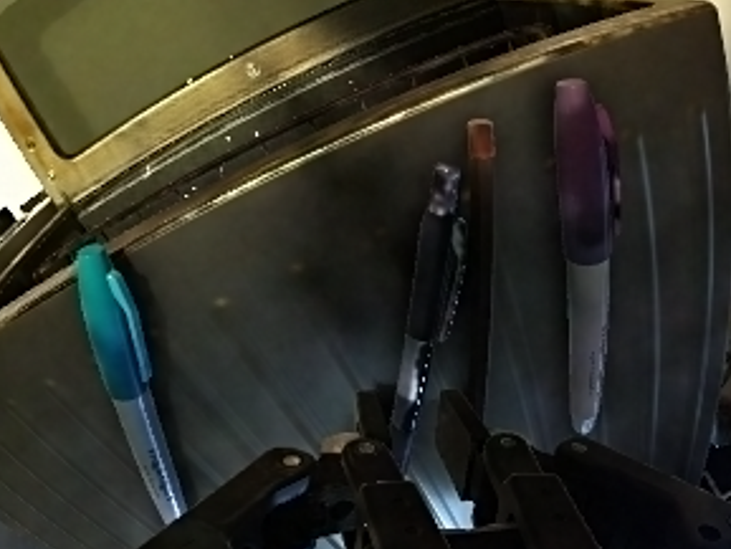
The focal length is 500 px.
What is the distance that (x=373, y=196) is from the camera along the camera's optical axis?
0.144 meters

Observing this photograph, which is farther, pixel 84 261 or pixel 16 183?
pixel 16 183

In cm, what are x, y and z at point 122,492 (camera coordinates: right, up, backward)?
(-11.6, -10.4, -20.6)

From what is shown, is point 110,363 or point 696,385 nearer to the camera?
point 110,363

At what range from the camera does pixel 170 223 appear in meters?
0.142

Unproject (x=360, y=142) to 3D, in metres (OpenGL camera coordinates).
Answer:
(-0.001, 0.036, -0.135)

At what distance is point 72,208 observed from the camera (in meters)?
0.315

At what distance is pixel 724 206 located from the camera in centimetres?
15.6

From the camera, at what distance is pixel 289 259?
152 millimetres

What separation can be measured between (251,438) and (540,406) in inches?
4.73

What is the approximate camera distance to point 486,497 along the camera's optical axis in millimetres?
121

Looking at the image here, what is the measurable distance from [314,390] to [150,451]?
0.068 m

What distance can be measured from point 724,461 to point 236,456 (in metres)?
0.472

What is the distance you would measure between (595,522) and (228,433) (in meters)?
0.139

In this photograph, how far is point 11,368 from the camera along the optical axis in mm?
162

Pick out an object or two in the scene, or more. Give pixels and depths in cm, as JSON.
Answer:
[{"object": "pencil", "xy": [481, 150], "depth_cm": 13.2}, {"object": "pen", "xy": [431, 302], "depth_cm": 15.1}]

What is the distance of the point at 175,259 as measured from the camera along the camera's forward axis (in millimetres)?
147
